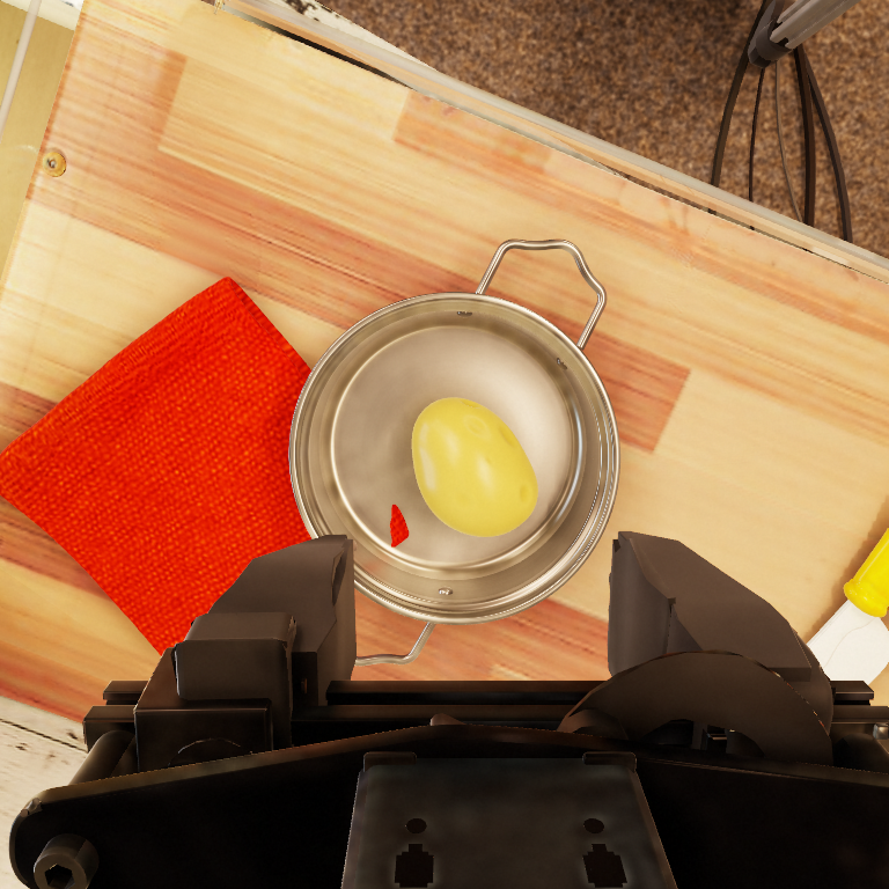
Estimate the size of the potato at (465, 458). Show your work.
Physical size ≈ 4.4 cm
Edge pixels: (434, 402), (506, 533)
Size in the image = √((506 - 434)² + (533 - 402)²) = 149 px
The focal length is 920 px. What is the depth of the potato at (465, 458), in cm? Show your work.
Depth = focal length · physical size / size in the image = 920 · 4.4 / 149 = 27.2 cm
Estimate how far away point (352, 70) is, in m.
0.283
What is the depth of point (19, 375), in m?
0.304
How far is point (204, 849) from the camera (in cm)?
9.5
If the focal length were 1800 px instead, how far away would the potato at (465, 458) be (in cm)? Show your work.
Depth = focal length · physical size / size in the image = 1800 · 4.4 / 149 = 53.2 cm
